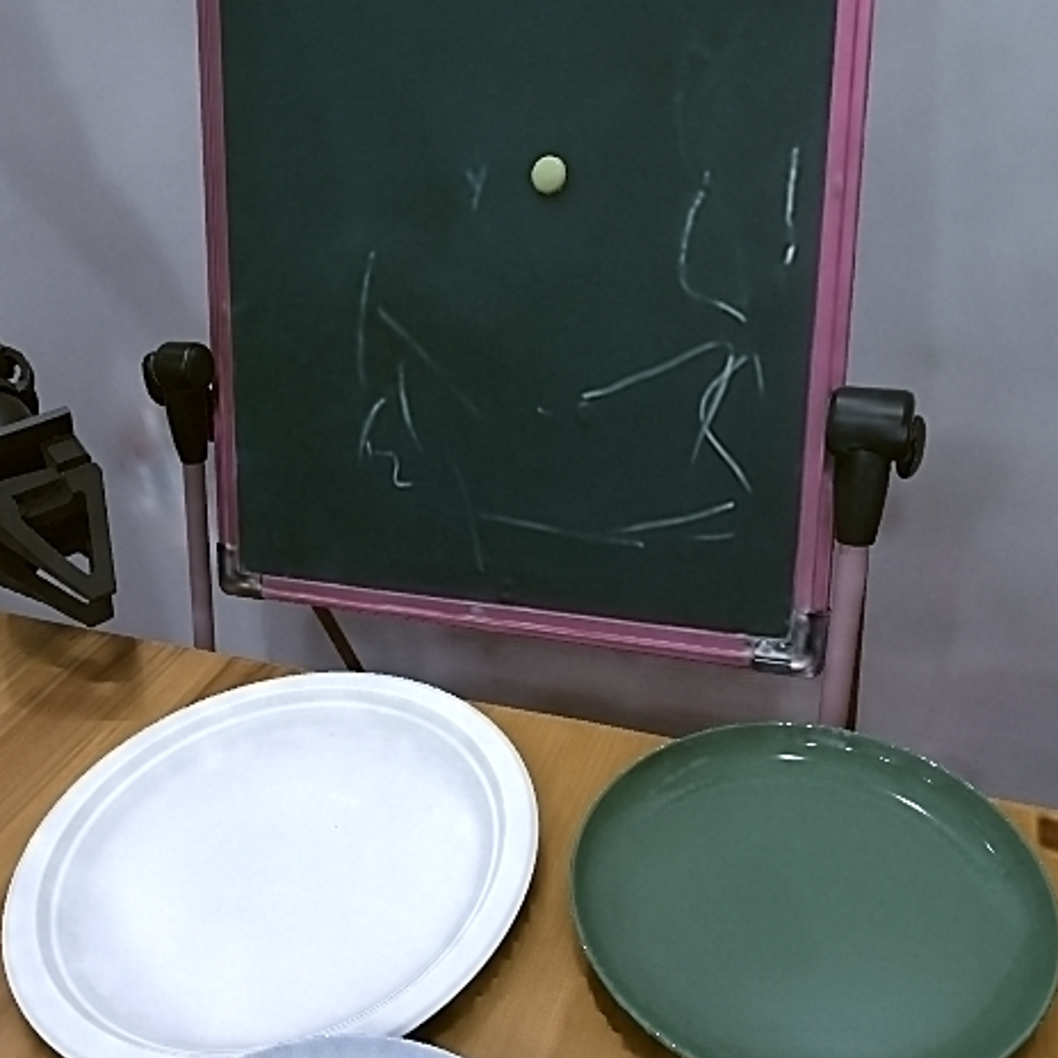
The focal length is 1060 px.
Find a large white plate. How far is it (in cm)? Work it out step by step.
Location: (220, 926)
Endpoints: (2, 939), (537, 808)
Size in the image = sqrt((537 - 2)^2 + (939 - 808)^2) = 551 px
Real size ≈ 22.9 cm
Distance from the camera = focal length * real size / size in the image = 1060 * 22.9 / 551 = 44.1 cm
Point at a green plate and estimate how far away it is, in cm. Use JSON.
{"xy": [894, 963], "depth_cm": 39.3}
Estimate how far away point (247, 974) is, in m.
0.431
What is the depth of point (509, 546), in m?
0.835
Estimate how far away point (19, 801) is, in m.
0.537
